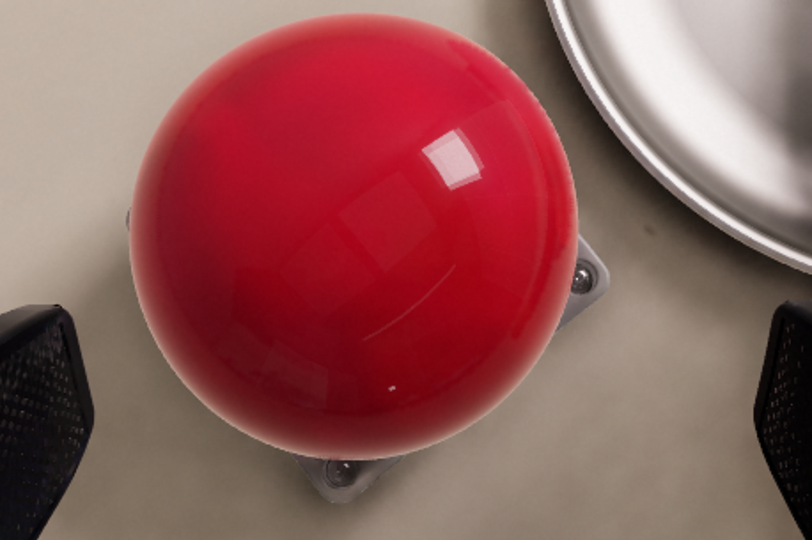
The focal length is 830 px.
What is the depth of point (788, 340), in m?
0.11
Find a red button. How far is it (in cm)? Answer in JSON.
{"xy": [339, 204], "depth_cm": 13.4}
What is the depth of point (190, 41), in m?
0.22
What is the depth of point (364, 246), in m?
0.13
